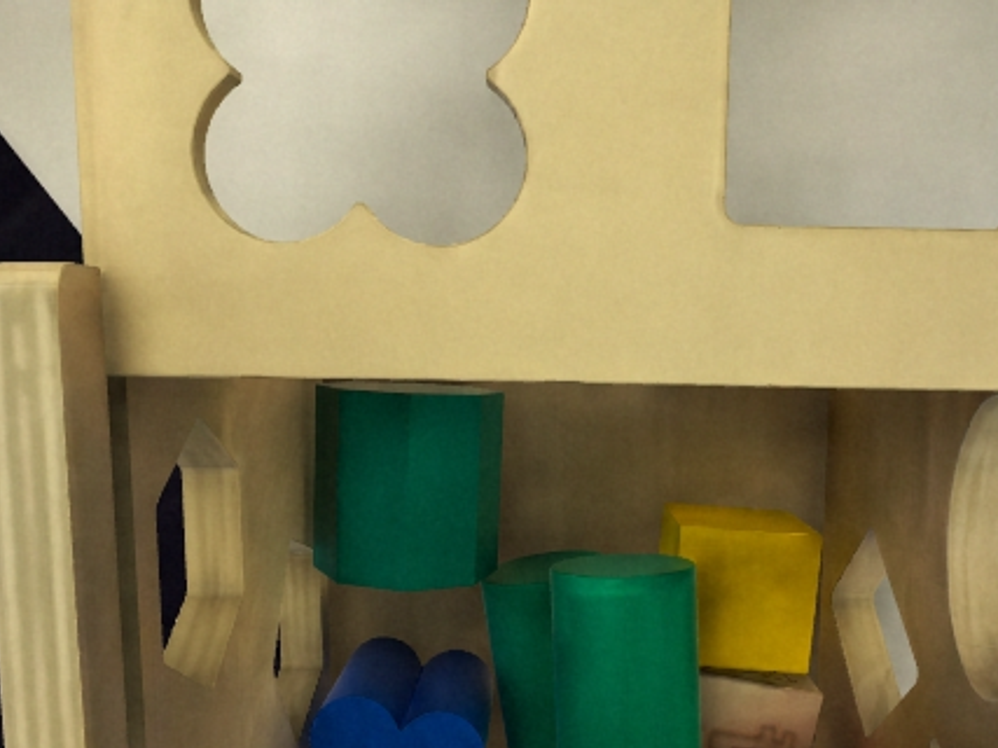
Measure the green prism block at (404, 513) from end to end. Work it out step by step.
Physical size ~ 4.4 cm
Opposite edges: (402, 591), (410, 383)
Size in the image = sqrt((410 - 402)**2 + (591 - 383)**2) = 208 px
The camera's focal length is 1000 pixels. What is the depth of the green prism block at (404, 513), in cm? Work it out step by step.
Depth = focal length * physical size / size in the image = 1000 * 4.4 / 208 = 21.2 cm
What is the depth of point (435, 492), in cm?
20.2
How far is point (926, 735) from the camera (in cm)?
17.7
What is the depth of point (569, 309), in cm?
11.8
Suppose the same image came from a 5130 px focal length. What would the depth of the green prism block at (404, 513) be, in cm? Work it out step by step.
Depth = focal length * physical size / size in the image = 5130 * 4.4 / 208 = 108.5 cm
